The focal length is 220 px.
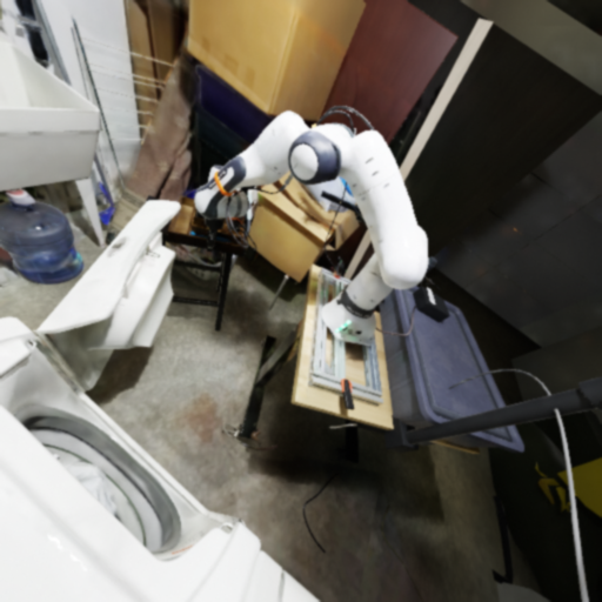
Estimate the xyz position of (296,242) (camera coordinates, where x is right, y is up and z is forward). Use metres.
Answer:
(-0.025, 0.349, 1.343)

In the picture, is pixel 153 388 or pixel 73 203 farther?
pixel 73 203

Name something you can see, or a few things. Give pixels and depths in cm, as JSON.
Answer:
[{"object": "small black box", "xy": [423, 294], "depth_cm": 91.1}, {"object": "blue water jug", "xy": [38, 235], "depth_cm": 104.1}, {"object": "washing machine door", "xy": [119, 292], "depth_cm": 52.1}, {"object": "large plastic storage box", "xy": [447, 360], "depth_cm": 79.4}]

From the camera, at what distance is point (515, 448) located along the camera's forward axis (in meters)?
0.658

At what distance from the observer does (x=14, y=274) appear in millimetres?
1228

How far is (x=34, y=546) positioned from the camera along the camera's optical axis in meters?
0.281

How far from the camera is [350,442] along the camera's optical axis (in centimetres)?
132.3

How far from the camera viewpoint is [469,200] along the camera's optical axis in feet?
5.620

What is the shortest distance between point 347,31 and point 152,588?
1864 millimetres

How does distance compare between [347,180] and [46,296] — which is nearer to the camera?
[347,180]

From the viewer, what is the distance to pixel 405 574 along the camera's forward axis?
3.843 ft

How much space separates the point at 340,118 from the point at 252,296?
52.35 inches

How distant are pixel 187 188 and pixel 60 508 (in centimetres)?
184.6

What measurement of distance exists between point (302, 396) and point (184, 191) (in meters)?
1.726

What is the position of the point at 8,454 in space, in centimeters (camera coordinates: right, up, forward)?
(-43.1, -22.6, 33.0)

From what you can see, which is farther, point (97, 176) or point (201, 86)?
point (97, 176)

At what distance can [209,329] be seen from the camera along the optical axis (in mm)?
1511

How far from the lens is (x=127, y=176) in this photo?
5.818 ft
